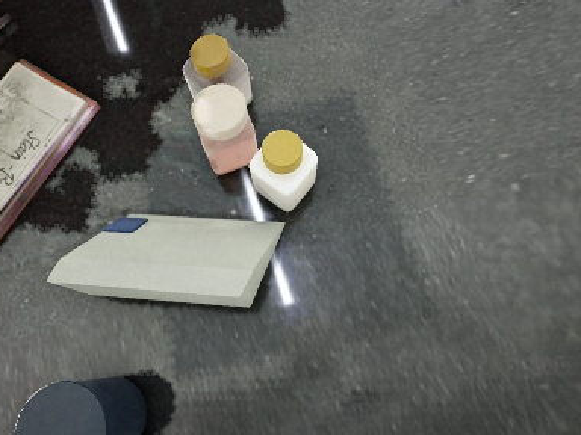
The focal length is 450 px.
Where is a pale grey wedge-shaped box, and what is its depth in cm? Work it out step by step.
Pixel: (153, 245)
Opposite edges: (69, 253), (267, 264)
Span in pixels = sqrt((267 - 69)**2 + (264 - 253)**2) = 198 px
Physical span ~ 13.0 cm
Distance = focal length * physical span / span in pixels = 450 * 13.0 / 198 = 29.5 cm
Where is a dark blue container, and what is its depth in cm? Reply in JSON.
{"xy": [132, 410], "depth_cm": 29.3}
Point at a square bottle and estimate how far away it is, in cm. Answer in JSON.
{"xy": [282, 188], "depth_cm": 30.6}
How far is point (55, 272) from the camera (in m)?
0.290
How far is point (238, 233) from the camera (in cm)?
32.8
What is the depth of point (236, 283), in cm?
27.5
